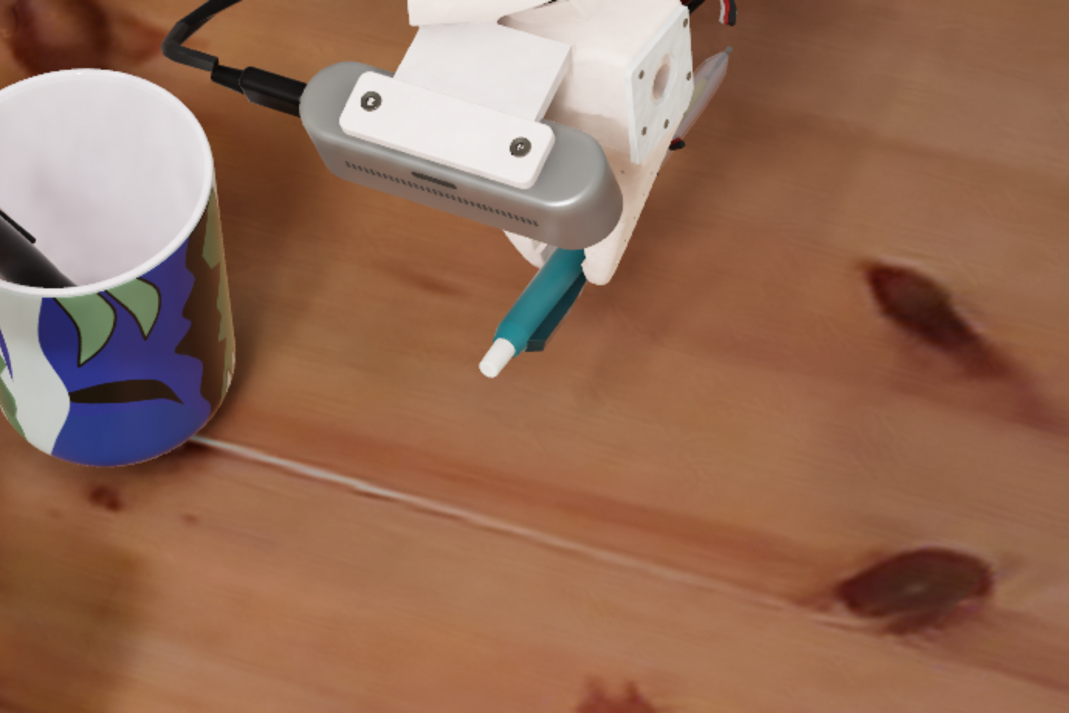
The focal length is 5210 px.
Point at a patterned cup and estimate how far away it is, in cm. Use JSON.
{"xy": [110, 340], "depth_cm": 147.3}
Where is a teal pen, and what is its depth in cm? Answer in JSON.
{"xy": [564, 289], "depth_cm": 146.7}
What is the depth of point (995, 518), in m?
1.493
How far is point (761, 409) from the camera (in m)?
1.525
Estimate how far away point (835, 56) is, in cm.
160.0
